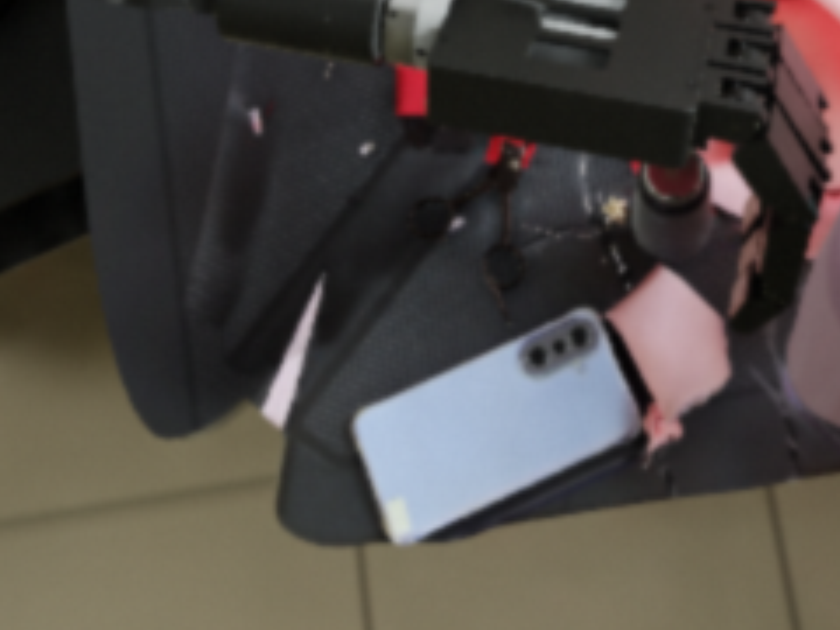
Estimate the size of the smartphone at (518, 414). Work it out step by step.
Real size ~ 17.0 cm
Edge pixels: (371, 482), (619, 368)
Size in pixels = sqrt((619 - 371)**2 + (482 - 368)**2) = 273 px
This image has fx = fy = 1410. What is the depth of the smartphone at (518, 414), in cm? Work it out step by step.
Depth = focal length * real size / size in pixels = 1410 * 17.0 / 273 = 87.8 cm
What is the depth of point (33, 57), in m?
1.292
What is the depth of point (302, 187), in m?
0.948
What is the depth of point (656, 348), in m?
0.875
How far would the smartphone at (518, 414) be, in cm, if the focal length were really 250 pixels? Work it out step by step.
Depth = focal length * real size / size in pixels = 250 * 17.0 / 273 = 15.6 cm
